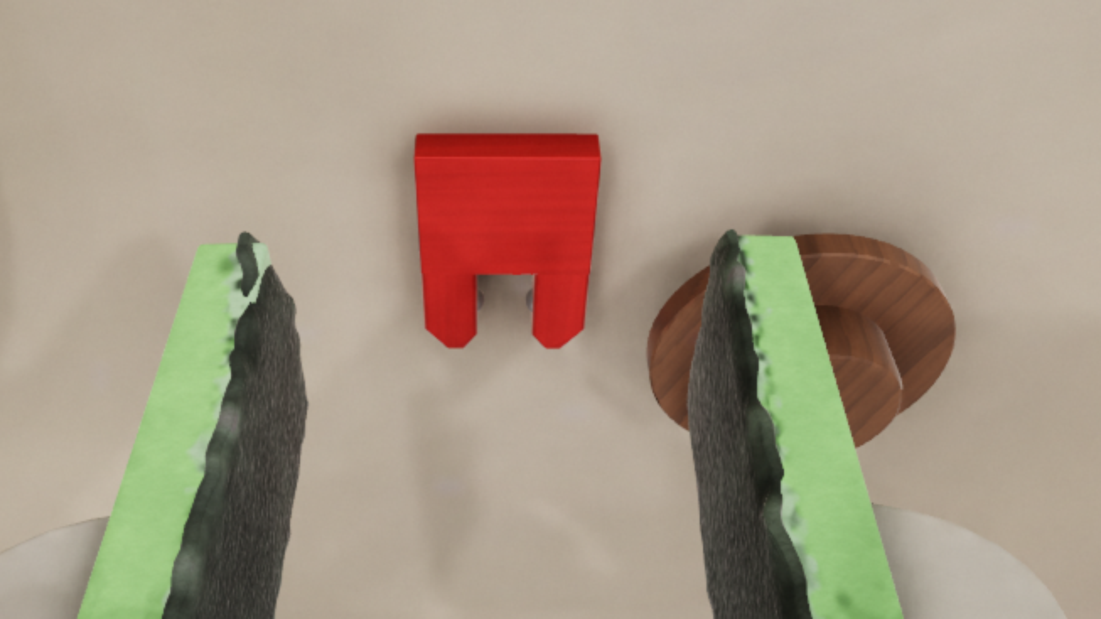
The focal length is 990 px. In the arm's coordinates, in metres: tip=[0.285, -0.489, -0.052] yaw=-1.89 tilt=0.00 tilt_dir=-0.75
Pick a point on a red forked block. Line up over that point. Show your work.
Red forked block: at (467, 203)
Spot straight below the gripper: (505, 118)
Offset right in the picture ≈ -0.004 m
Offset up in the picture ≈ -0.009 m
Picture right, in the arm's axes = (cos(yaw), sin(yaw)) = (cos(-1.89), sin(-1.89)) = (-0.314, -0.949)
Picture up, in the arm's axes = (-sin(yaw), cos(yaw)) = (0.949, -0.314)
Move = offset right × picture right + offset up × picture up = -0.004 × (-0.314, -0.949) + (-0.009) × (0.949, -0.314) = (-0.007, 0.007) m
Goal = tip + move = (0.285, -0.489) + (-0.007, 0.007) = (0.278, -0.482) m
Length of the move = √((-0.007)² + 0.007²) = 0.010 m
Lined up before the move (within 0.02 m)? 0.010 < 0.02, so yes
